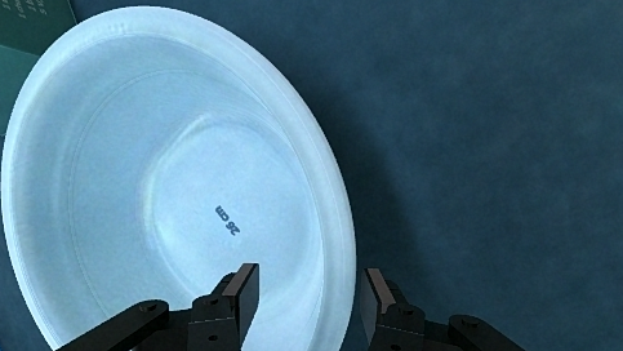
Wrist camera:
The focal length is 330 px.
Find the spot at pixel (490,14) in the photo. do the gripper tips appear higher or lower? lower
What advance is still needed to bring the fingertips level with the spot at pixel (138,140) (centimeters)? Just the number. 13
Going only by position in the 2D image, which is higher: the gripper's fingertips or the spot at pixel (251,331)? the gripper's fingertips
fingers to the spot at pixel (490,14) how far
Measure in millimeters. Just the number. 188
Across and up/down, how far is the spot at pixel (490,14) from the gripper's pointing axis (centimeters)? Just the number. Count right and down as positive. (10, -14)
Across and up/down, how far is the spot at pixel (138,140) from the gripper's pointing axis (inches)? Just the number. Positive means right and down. (-6, -3)
